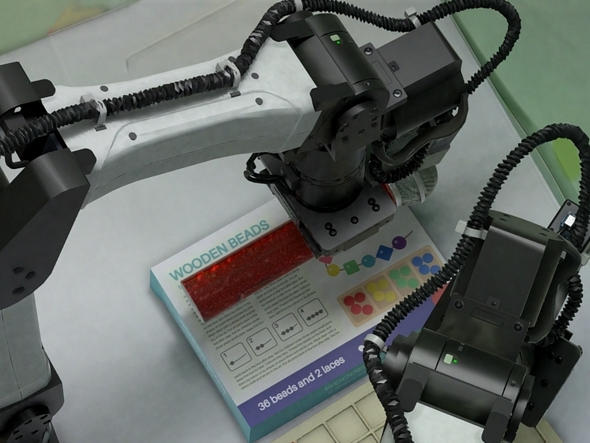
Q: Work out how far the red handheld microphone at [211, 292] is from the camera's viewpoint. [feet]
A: 3.9ft
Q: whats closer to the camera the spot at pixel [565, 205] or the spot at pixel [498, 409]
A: The spot at pixel [498, 409]
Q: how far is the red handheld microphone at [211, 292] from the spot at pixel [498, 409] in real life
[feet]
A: 1.2ft
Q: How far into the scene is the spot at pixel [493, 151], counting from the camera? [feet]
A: 4.4ft
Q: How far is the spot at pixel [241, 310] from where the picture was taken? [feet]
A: 4.1ft
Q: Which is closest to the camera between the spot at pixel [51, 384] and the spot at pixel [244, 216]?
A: The spot at pixel [51, 384]
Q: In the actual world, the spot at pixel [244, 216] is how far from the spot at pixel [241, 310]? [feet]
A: 0.3ft
